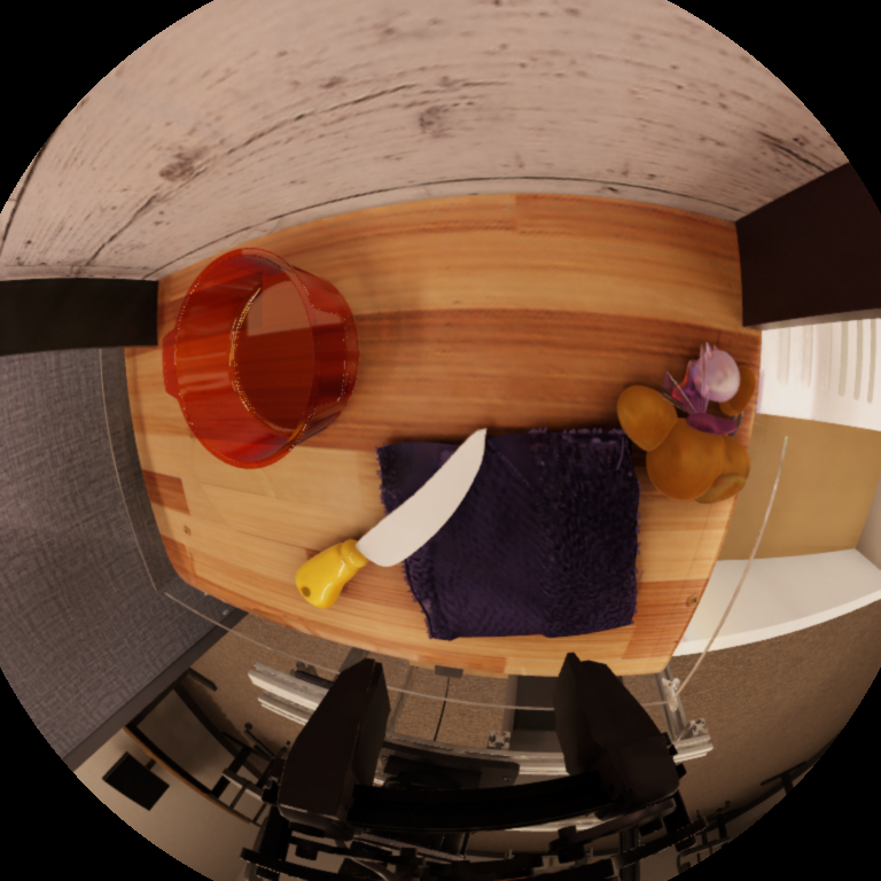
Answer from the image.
From the camera, how far is the knife at pixel x=420, y=524? Give it in centimetres. Format: JSON Answer: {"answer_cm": 14.2}
How far the fingers are from the purple rag at pixel x=546, y=559? Give it in centimetres. Format: JSON Answer: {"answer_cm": 6.2}
For alignment with the orange-red container at pixel x=259, y=311, what lateral step should the arm take? Give it in centimetres. Format: JSON Use signs: + is left. Answer: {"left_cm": 9.7}
What distance is pixel x=458, y=536 from the robot's fingertips? Give it in centimetres. Format: JSON Answer: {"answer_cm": 6.6}
